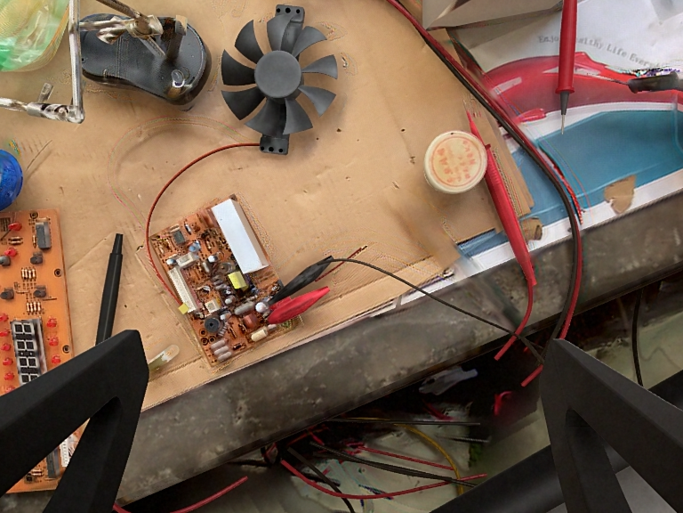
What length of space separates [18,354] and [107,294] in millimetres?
83

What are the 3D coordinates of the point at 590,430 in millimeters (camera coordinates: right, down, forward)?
(49, 34, 106)

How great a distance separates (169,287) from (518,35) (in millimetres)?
335

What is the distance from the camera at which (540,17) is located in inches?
16.21

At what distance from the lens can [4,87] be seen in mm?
417

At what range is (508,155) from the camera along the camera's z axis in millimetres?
415

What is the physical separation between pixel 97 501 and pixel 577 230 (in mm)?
385

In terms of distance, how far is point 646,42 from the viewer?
0.411 metres

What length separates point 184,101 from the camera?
1.330 feet

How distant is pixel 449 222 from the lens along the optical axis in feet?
1.357

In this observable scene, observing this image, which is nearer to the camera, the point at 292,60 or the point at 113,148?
the point at 292,60

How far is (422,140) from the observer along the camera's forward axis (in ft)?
1.352

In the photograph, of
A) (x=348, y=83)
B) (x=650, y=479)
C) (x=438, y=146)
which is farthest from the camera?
(x=348, y=83)

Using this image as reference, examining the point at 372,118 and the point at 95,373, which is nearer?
the point at 95,373

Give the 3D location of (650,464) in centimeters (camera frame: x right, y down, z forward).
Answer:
(4.5, 3.0, 7.8)

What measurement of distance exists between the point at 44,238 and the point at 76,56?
147 mm

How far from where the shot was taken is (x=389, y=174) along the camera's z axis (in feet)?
1.356
